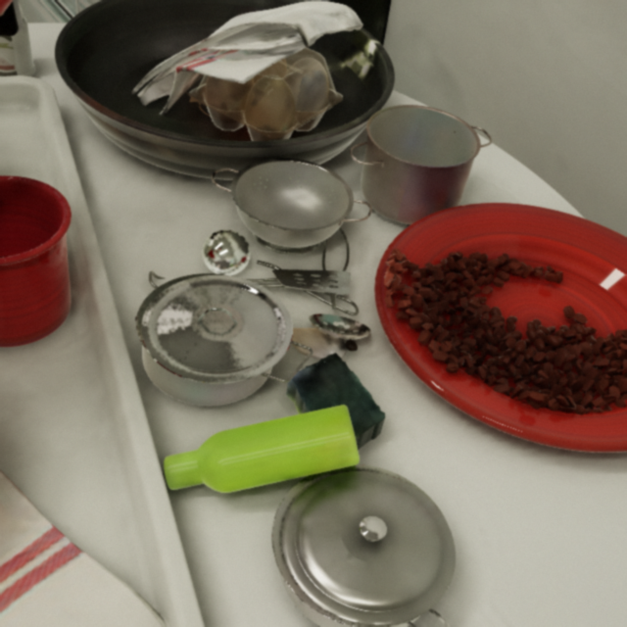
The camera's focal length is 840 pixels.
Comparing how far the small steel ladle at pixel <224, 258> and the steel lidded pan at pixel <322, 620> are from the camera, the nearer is the steel lidded pan.
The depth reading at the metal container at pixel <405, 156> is 0.768 m.
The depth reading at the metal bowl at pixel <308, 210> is 0.704 m.
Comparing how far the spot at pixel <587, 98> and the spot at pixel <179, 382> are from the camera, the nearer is the spot at pixel <179, 382>.
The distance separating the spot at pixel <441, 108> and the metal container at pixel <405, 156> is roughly 0.307 m.
